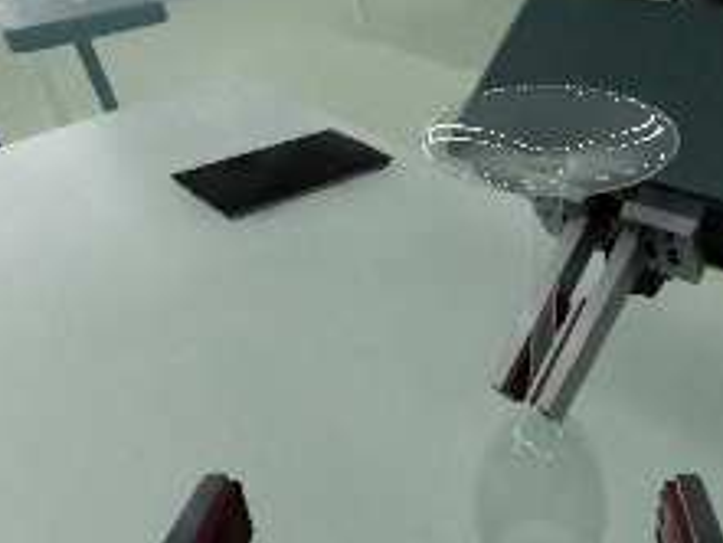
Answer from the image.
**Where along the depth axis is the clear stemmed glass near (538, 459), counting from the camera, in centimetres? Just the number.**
20.7

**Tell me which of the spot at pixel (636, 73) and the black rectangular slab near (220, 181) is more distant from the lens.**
black rectangular slab near (220, 181)

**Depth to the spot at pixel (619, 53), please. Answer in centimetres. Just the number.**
21.0

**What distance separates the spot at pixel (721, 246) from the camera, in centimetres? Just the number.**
19.3

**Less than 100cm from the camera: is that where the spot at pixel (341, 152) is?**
Yep

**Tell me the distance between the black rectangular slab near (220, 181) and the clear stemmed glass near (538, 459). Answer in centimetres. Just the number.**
58.2

